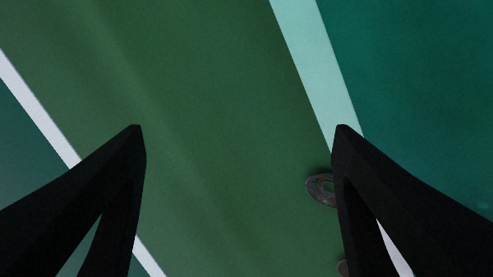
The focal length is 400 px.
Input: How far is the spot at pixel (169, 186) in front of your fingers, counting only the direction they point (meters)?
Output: approx. 0.219 m
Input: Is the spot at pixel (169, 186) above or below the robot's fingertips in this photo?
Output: below
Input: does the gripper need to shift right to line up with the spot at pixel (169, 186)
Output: no
